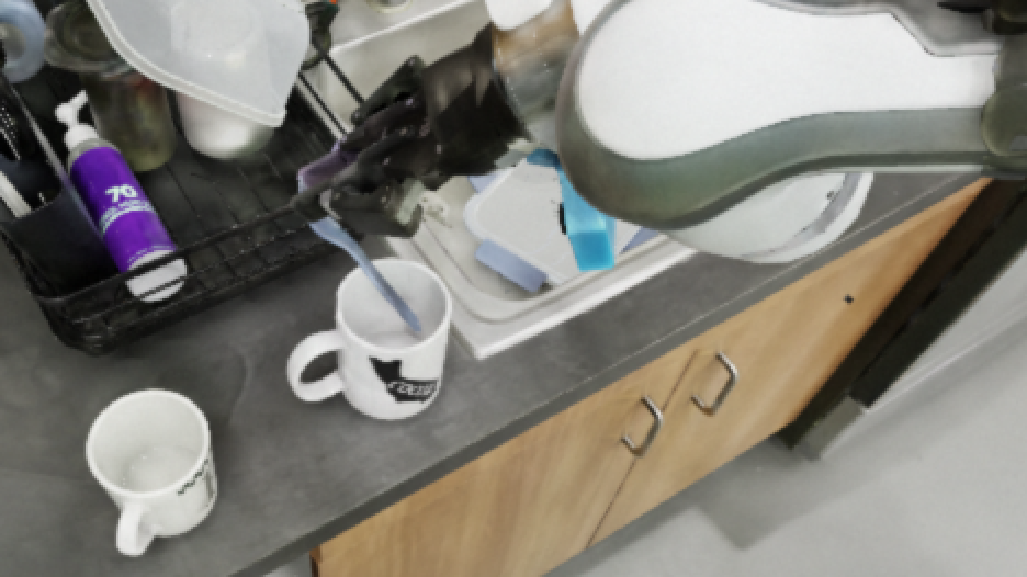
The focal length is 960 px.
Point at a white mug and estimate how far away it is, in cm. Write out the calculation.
Pixel: (145, 464)
Endpoints: (129, 392), (179, 533)
Span in the image = √((179 − 129)² + (533 − 392)²) = 150 px
Actual span ≈ 11.2 cm
Distance from the camera = focal length × actual span / span in the image = 960 × 11.2 / 150 = 71.7 cm
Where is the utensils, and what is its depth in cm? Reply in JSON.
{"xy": [336, 231], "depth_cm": 66.4}
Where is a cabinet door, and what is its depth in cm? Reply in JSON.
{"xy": [723, 417], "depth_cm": 133.5}
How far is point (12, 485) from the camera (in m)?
0.739
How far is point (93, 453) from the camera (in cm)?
66.2
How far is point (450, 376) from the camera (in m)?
0.807
